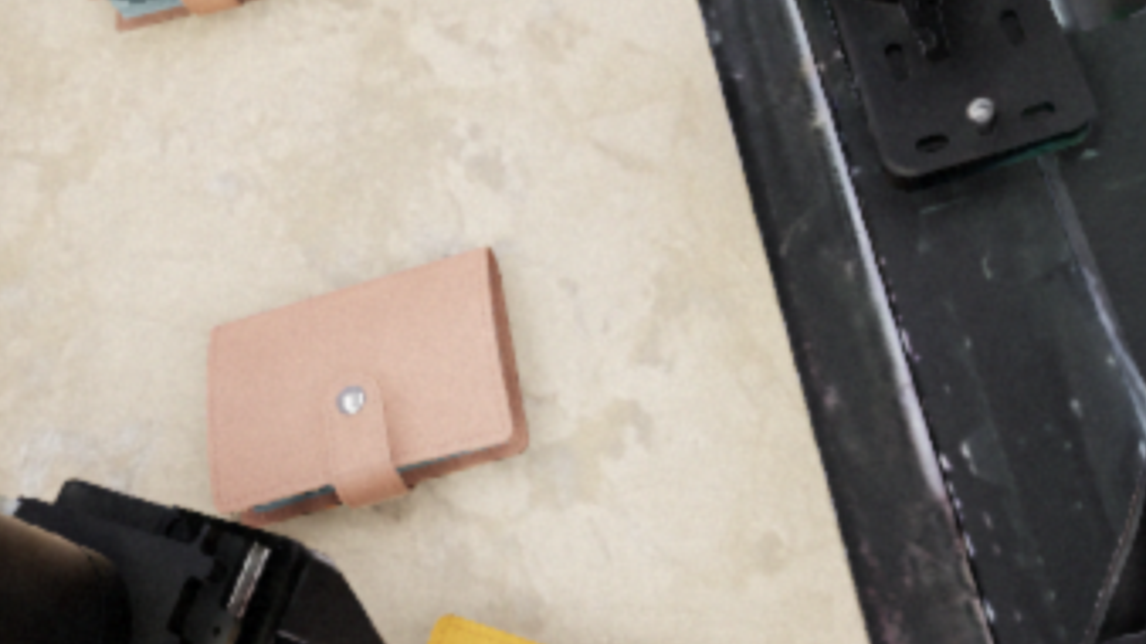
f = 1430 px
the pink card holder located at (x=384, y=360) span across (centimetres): 11.1
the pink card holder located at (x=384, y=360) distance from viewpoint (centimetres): 49.6
